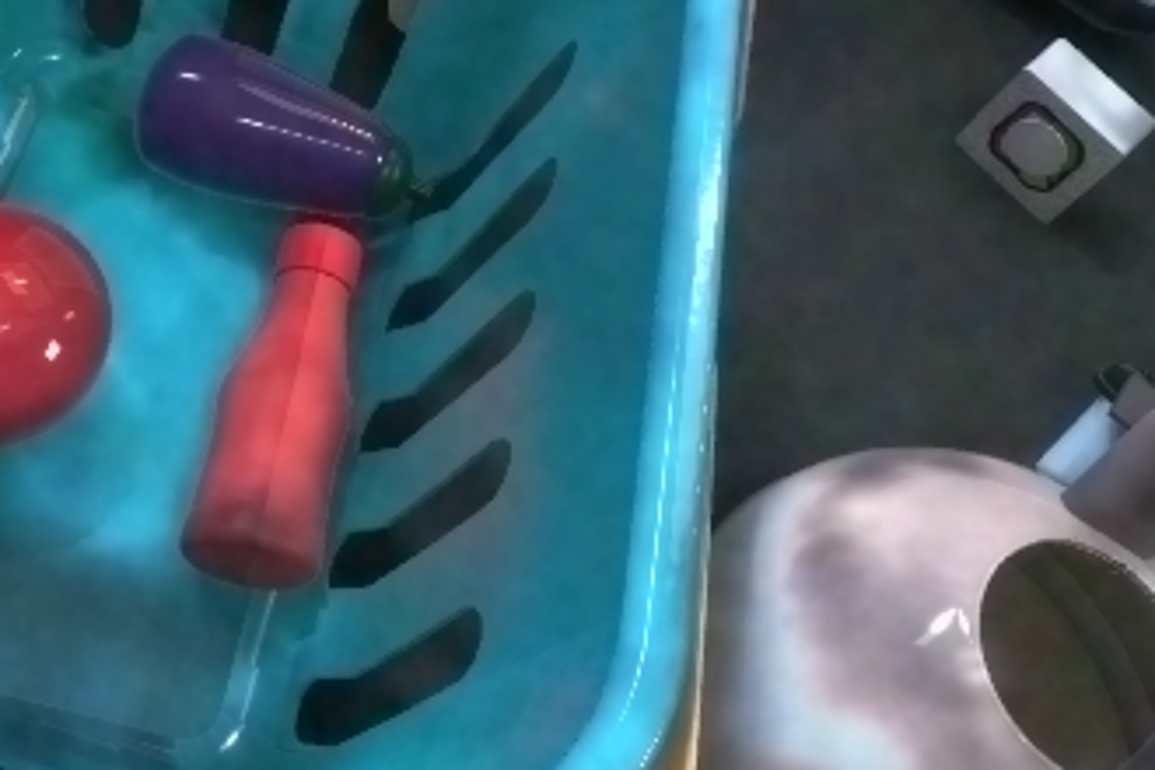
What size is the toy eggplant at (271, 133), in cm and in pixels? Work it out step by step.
Physical span: about 7.3 cm
Opposite edges: (140, 90), (433, 188)
Span in the image = sqrt((433 - 140)^2 + (188 - 90)^2) = 309 px
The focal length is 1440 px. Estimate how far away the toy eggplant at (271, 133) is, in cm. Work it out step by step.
Distance from the camera = focal length * physical span / span in the image = 1440 * 7.3 / 309 = 34.0 cm
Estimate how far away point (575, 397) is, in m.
0.23
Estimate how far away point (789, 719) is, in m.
0.28
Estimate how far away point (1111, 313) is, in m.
0.42
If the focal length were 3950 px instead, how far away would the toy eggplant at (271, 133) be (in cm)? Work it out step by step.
Distance from the camera = focal length * physical span / span in the image = 3950 * 7.3 / 309 = 93.3 cm
